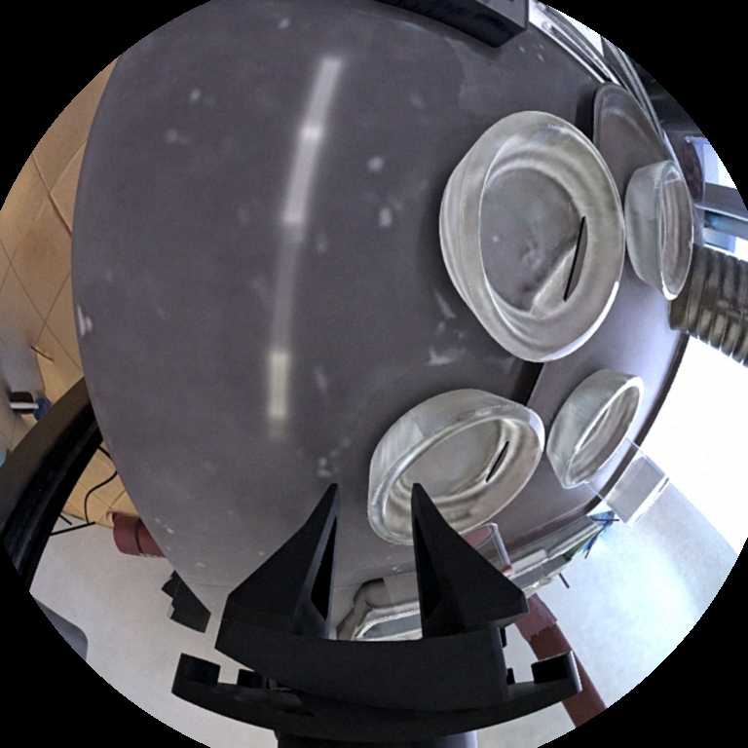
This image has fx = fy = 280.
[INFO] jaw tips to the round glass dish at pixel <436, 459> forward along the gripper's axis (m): 0.03
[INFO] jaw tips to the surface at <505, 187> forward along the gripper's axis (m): 0.03
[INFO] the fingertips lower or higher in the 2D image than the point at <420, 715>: higher
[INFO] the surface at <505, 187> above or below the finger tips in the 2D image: above
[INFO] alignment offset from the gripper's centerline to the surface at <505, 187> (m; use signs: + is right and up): (+0.05, +0.13)
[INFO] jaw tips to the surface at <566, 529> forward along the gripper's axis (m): 0.07
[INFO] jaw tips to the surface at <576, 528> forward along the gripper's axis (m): 0.07
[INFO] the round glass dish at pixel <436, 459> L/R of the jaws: right
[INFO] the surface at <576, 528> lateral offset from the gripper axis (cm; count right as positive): +31
